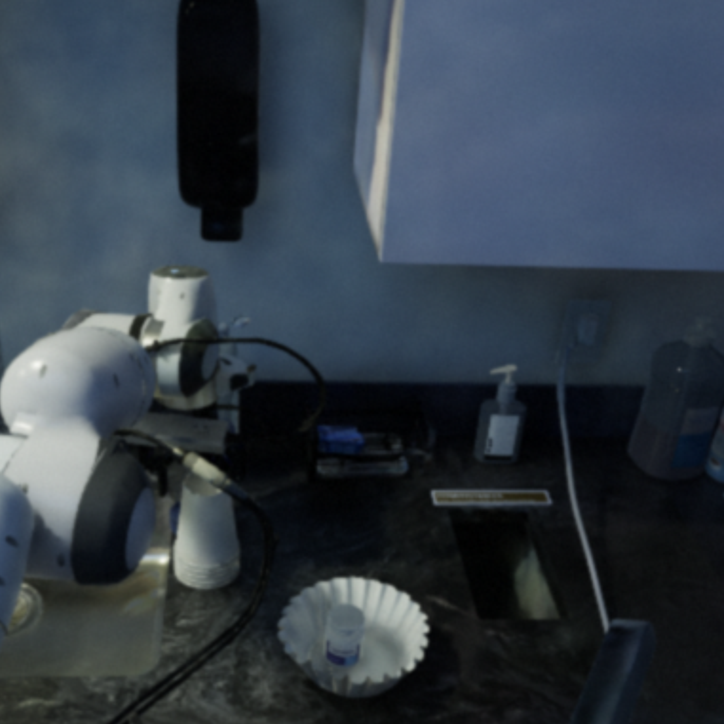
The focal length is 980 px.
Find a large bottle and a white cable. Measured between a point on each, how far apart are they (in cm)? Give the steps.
Large bottle: at (690, 373), depth ≈ 147.5 cm
White cable: at (586, 333), depth ≈ 155.8 cm
Difference in the image plane ≈ 15.0 cm
Depth difference = 155.8 - 147.5 = 8.3 cm
Total distance = √(difference in the image plane² + depth difference²) = √(15.0² + 8.3²) = 17.1 cm
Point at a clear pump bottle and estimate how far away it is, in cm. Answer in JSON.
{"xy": [502, 409], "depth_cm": 153.0}
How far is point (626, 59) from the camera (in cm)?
102.4
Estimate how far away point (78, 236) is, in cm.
144.2
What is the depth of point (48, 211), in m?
1.420
